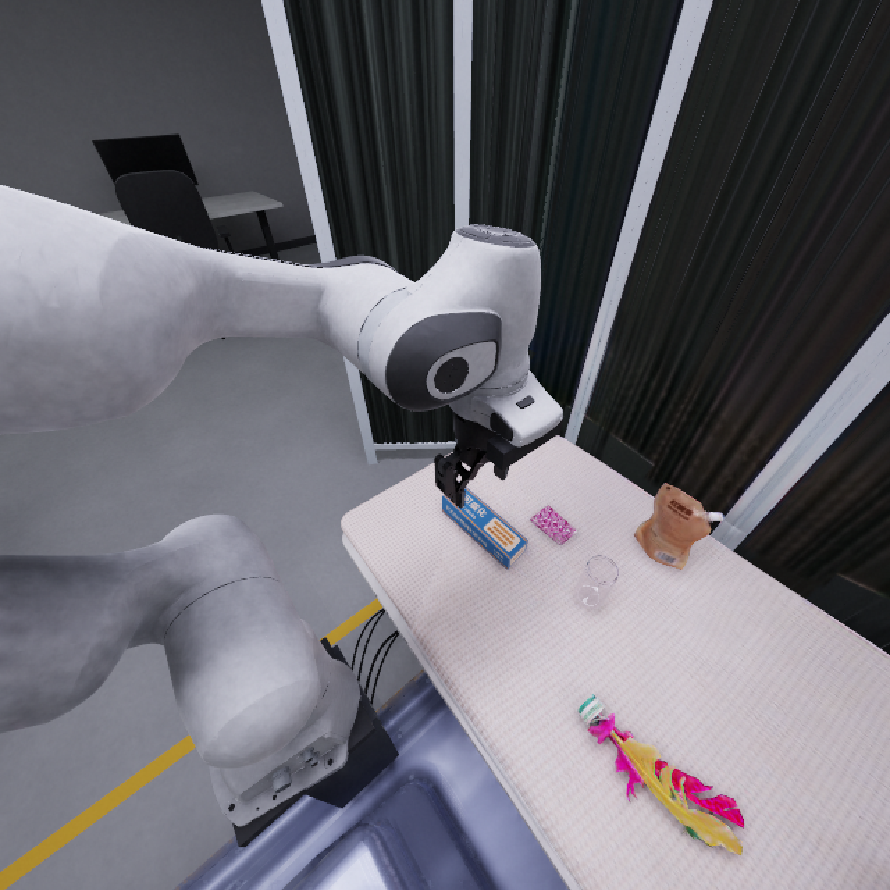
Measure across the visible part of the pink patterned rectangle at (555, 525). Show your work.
Physical size ≈ 8.4 cm
Edges: (539, 511), (568, 537)
Apparent size = √((568 - 539)² + (537 - 511)²) = 39 px
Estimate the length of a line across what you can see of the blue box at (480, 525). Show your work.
Physical size ≈ 7.8 cm
Edges: (471, 537), (494, 510)
Apparent size = √((494 - 471)² + (537 - 510)²) = 35 px
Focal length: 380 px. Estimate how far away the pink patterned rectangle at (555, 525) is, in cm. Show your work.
Distance from the camera = focal length · physical size / apparent size = 380 · 8.4 / 39 = 81.8 cm
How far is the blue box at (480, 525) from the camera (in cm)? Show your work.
Distance from the camera = focal length · physical size / apparent size = 380 · 7.8 / 35 = 84.7 cm
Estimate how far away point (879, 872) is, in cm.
47.9
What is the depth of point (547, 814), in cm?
52.4
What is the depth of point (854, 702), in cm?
60.9
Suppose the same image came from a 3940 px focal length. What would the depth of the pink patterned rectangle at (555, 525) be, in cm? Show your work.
Distance from the camera = focal length · physical size / apparent size = 3940 · 8.4 / 39 = 848.6 cm
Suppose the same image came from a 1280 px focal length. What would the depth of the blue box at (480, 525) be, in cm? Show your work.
Distance from the camera = focal length · physical size / apparent size = 1280 · 7.8 / 35 = 285.3 cm
